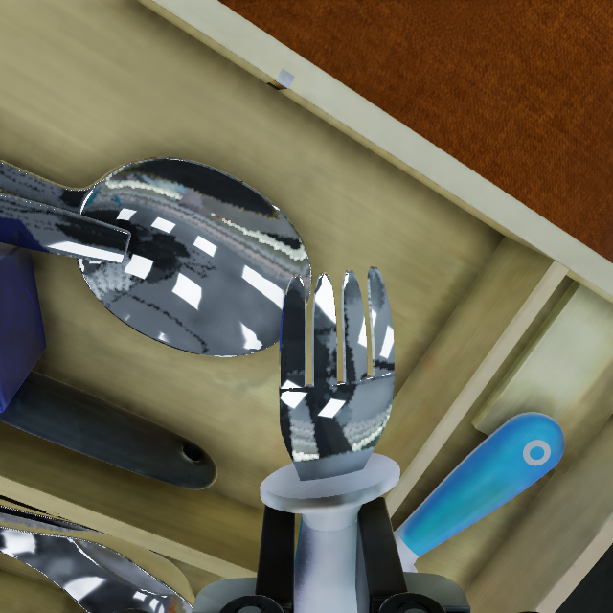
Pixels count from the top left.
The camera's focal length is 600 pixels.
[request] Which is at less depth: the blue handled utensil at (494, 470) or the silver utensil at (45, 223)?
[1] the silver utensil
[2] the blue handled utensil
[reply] [1] the silver utensil
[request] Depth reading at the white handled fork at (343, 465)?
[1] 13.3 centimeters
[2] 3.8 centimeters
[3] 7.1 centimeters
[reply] [1] 13.3 centimeters
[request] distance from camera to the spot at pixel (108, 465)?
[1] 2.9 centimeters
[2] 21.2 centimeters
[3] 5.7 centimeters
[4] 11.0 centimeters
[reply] [2] 21.2 centimeters
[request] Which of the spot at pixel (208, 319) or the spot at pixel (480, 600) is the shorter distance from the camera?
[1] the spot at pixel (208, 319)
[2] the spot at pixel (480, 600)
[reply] [1] the spot at pixel (208, 319)
